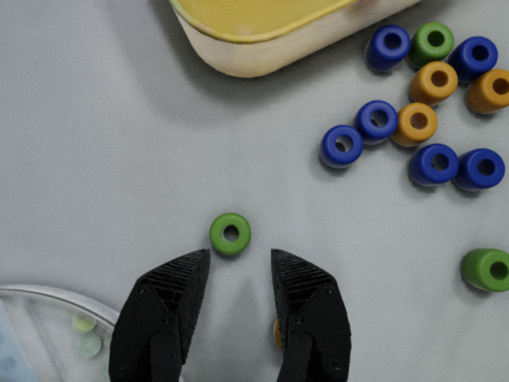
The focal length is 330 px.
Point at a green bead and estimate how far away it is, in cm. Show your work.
Pixel: (495, 265)
Edge pixels: (485, 248), (485, 290)
Size in pixels = 290 − 248 = 42 px
Real size ≈ 2.7 cm
Distance = focal length × real size ÷ size in pixels = 330 × 2.7 ÷ 42 = 21.2 cm
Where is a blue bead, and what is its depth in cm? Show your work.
Pixel: (327, 154)
Edge pixels: (324, 162), (357, 130)
Size in pixels = √((357 − 324)² + (162 − 130)²) = 46 px
Real size ≈ 3.0 cm
Distance = focal length × real size ÷ size in pixels = 330 × 3.0 ÷ 46 = 21.5 cm
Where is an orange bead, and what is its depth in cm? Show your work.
Pixel: (439, 79)
Edge pixels: (420, 69), (446, 99)
Size in pixels = √((446 − 420)² + (99 − 69)²) = 40 px
Real size ≈ 2.7 cm
Distance = focal length × real size ÷ size in pixels = 330 × 2.7 ÷ 40 = 22.3 cm
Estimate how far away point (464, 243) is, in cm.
23.5
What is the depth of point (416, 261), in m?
0.233
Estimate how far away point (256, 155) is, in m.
0.241
